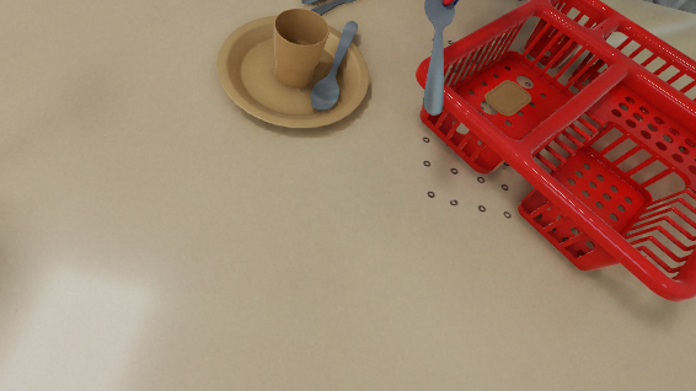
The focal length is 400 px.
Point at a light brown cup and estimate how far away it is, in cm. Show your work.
Pixel: (301, 52)
Endpoints: (301, 8), (301, 86)
Size in pixels = 86 - 8 = 78 px
True size ≈ 7.9 cm
Distance = focal length × true size / size in pixels = 400 × 7.9 / 78 = 40.5 cm
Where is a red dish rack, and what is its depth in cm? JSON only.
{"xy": [597, 225], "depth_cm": 30.6}
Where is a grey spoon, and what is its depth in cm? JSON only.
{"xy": [435, 7], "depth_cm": 36.6}
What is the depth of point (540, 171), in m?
0.326
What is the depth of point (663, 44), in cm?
44.2
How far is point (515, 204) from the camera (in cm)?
39.1
